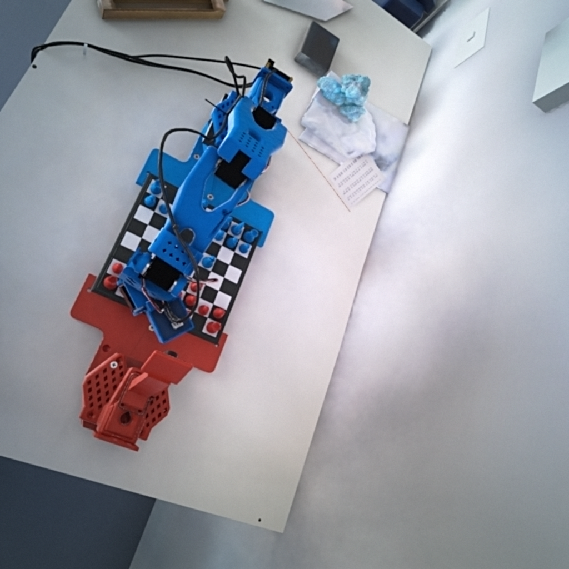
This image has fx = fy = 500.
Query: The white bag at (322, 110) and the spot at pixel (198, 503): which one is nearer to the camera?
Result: The nearer one is the spot at pixel (198, 503).
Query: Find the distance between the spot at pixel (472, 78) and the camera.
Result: It's about 826 millimeters away.
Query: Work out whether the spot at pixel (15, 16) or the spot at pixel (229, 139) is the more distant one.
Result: That would be the spot at pixel (15, 16).
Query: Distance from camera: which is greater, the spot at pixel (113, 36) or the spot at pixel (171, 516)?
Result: The spot at pixel (171, 516), by depth.
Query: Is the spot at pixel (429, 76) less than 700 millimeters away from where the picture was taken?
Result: No
